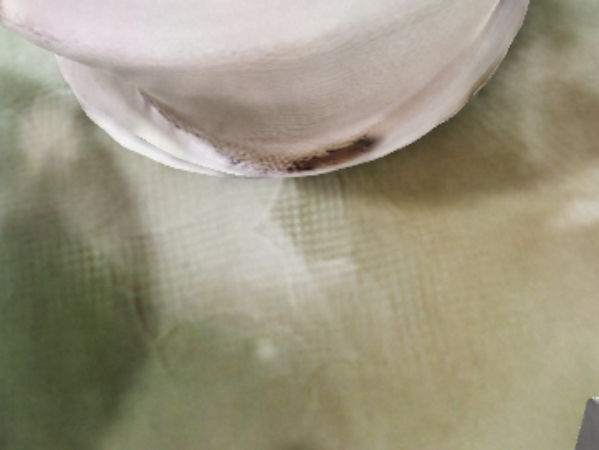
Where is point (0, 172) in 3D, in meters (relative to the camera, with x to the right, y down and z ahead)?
(-0.102, -0.018, 0.195)

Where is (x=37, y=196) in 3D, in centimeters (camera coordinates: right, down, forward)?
(-8.7, -1.0, 19.0)

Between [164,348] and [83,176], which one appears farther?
[83,176]

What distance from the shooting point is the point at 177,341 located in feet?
0.549

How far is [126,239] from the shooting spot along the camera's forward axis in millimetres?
181

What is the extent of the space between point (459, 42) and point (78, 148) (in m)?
0.127

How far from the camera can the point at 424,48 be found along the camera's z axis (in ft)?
0.450

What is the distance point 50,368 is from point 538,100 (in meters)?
0.172

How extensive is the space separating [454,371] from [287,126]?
80mm

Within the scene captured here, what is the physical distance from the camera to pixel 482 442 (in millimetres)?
149

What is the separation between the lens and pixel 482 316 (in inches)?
6.36

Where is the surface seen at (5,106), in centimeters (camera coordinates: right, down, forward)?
(-10.6, -4.3, 20.5)

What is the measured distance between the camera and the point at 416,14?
0.116 m

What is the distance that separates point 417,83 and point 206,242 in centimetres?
7.8

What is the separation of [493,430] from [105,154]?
144 millimetres

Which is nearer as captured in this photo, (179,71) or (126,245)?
(179,71)

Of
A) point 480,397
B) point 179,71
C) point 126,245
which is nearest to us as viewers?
point 179,71

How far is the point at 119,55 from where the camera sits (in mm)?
119

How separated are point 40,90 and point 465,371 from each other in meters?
0.171

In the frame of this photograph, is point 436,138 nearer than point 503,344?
No

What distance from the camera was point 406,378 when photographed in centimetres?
15.7

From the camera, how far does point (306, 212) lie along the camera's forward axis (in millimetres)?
178

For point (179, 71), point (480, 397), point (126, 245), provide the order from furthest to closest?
point (126, 245)
point (480, 397)
point (179, 71)
